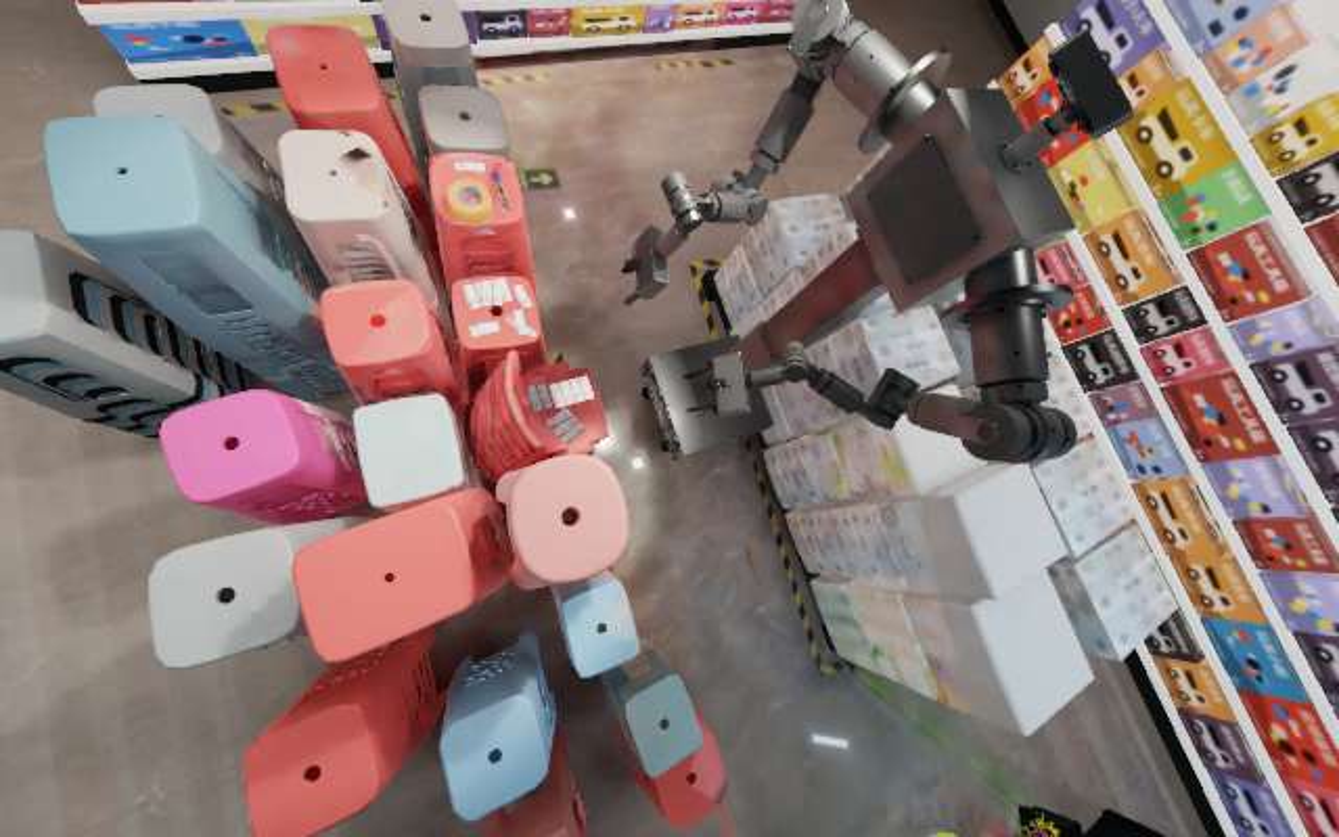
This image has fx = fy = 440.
### What is the width of the pink stool at (540, 501)?
~0.24m.

### Work out whether the beige stool at (331, 197) or the pink stool at (540, 501) is the more distant one.
The beige stool.

### How far off is the stool at (373, 352) from whoever took this picture?
~1.35m.

